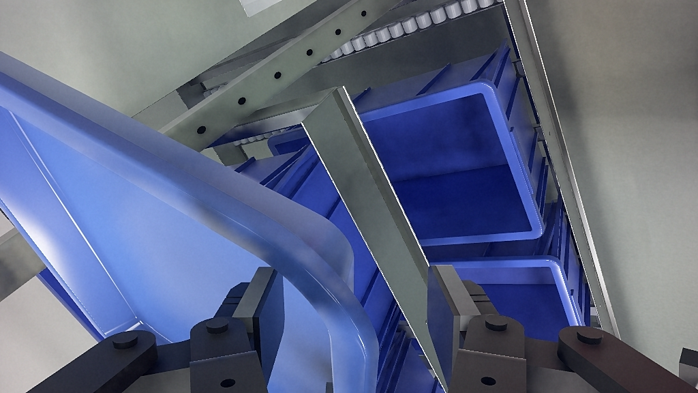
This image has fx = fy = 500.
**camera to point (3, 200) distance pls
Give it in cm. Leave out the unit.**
28.9

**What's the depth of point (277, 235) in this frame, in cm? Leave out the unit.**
11.5

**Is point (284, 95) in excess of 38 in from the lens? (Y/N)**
Y.

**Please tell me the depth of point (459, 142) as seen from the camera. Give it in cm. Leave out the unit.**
118.8

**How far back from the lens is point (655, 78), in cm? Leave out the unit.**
107.1

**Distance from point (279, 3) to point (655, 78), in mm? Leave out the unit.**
811

